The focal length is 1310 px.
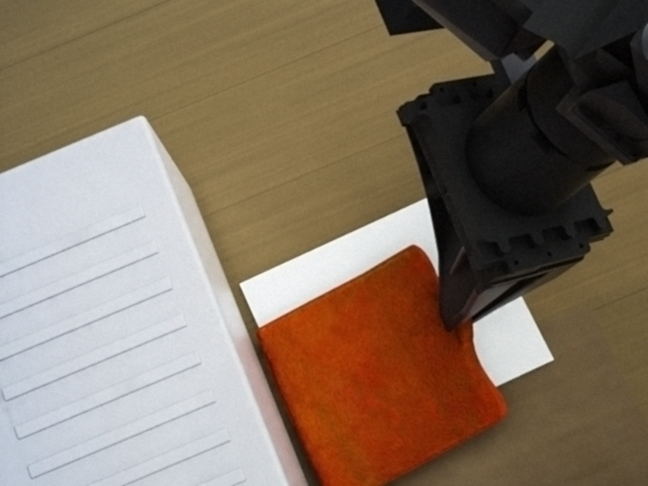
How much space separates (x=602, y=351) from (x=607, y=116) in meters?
0.258

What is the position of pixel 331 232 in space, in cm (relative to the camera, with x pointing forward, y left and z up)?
(74.8, -0.4, 0.6)

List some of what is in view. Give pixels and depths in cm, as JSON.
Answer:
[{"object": "orange folded towel", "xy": [377, 375], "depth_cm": 70.4}]

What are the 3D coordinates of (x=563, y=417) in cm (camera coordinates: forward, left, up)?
(70.8, -13.0, -9.4)

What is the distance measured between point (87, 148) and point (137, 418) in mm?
137

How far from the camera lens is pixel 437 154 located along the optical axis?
615mm

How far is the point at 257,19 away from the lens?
2.581 feet

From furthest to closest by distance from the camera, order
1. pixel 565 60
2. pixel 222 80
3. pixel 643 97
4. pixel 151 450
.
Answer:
pixel 222 80 → pixel 151 450 → pixel 565 60 → pixel 643 97

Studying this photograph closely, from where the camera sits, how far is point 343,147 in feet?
2.495

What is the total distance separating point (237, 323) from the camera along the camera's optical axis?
68.7 cm

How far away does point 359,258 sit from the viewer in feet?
2.426

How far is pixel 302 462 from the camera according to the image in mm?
715

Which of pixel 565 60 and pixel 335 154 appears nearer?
pixel 565 60

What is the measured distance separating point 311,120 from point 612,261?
19.1 cm

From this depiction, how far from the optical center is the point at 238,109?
77.3 cm

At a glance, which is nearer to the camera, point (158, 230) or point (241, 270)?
point (158, 230)

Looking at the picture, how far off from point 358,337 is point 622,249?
0.513ft

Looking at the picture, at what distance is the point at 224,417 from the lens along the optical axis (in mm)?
603
